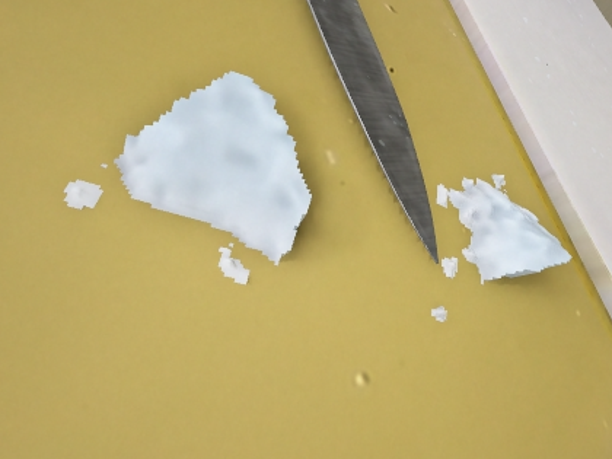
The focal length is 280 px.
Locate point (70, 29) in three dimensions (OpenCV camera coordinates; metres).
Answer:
(-0.066, -0.057, 0.088)

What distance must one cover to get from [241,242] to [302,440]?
0.051m

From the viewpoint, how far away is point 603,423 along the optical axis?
0.091 metres

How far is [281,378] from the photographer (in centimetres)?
7.1

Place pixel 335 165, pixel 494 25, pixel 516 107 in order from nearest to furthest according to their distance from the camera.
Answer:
1. pixel 335 165
2. pixel 516 107
3. pixel 494 25

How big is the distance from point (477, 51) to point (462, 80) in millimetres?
30

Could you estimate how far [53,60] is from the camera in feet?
0.275

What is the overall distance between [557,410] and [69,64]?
18.6cm

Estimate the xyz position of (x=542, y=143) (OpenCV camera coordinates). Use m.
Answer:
(0.120, -0.043, 0.127)

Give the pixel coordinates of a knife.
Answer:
(366, 66)

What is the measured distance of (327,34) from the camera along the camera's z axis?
110 millimetres

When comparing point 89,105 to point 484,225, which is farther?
point 484,225

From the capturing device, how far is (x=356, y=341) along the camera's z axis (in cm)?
7.9

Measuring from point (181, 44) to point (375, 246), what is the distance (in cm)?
9.2

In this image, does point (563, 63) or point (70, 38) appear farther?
point (563, 63)

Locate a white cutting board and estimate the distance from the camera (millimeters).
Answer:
(602, 185), 130 millimeters

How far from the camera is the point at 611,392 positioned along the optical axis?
0.097 m

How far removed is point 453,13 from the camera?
0.521 feet

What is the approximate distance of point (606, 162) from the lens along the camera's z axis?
0.140m
